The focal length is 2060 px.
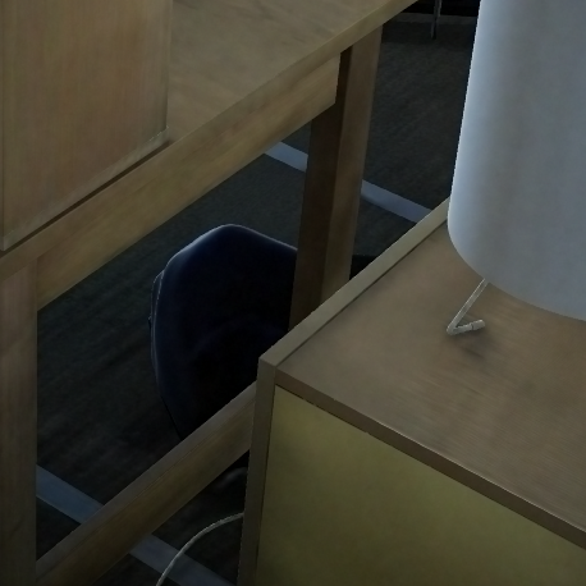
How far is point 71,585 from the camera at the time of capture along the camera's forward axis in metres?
2.334

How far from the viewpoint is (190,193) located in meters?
2.177

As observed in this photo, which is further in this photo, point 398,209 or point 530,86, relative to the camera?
point 398,209

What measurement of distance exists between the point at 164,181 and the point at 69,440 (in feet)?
2.631

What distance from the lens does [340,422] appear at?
1.866 meters

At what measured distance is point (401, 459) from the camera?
1.843m

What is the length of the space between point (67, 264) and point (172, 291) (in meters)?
0.824

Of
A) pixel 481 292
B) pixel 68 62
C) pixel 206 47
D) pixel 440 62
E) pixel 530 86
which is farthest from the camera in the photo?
pixel 440 62

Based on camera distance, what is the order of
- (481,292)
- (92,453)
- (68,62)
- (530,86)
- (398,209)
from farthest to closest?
(398,209)
(92,453)
(481,292)
(68,62)
(530,86)

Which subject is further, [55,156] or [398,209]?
[398,209]

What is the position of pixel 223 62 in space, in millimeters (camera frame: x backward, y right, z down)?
(-2191, -74, -246)

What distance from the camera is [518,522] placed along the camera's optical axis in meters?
1.793

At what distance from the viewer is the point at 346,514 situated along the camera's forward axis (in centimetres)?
192.5

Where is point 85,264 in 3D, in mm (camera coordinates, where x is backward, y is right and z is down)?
(-2064, -209, -29)

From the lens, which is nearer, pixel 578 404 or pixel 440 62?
pixel 578 404

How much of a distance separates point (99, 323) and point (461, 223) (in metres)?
1.266

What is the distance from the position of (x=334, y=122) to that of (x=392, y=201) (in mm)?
965

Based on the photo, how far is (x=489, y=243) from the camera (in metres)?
1.813

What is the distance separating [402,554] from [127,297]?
4.125 ft

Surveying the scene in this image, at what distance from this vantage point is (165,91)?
79.63 inches

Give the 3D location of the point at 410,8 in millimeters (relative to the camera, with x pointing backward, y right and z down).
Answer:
(-3700, 211, -513)

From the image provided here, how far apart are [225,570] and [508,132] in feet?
3.573

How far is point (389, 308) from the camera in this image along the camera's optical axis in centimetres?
196.1
